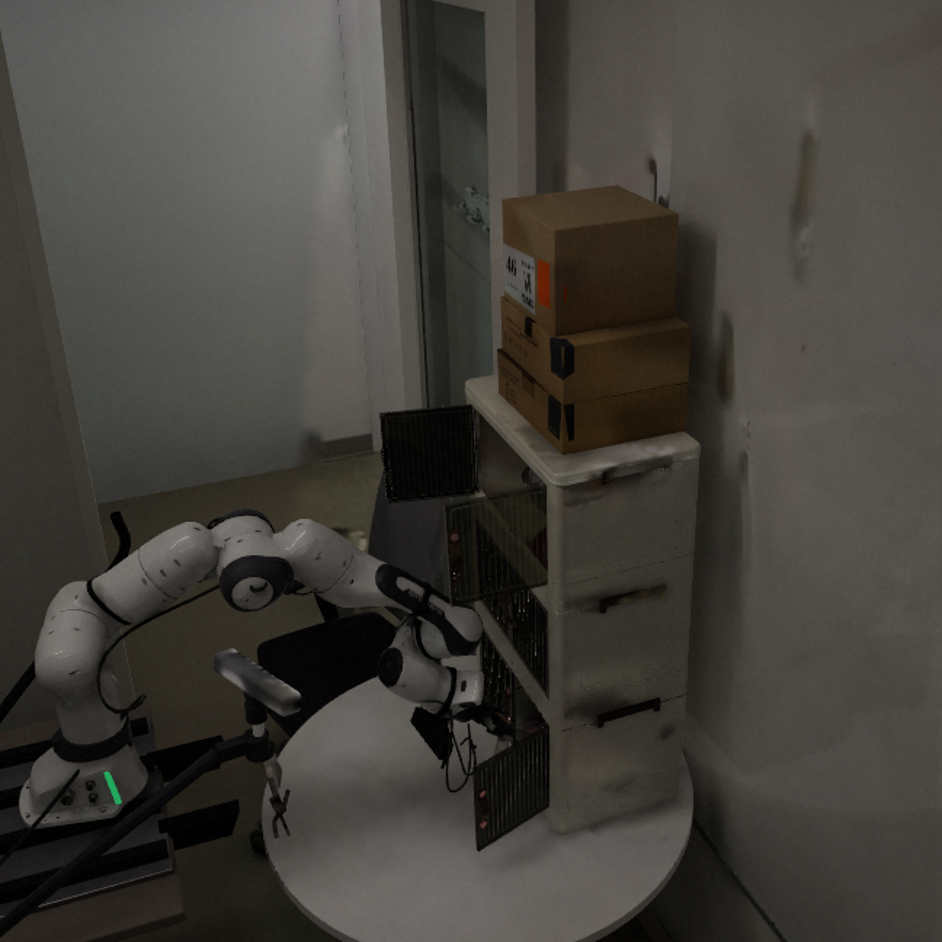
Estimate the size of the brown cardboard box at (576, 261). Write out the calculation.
True size ≈ 32.9 cm
Opposite edges: (504, 270), (677, 249)
Apparent size = √((677 - 504)² + (270 - 249)²) = 174 px
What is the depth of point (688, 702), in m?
2.477
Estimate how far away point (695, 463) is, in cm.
205.8
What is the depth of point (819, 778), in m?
2.041
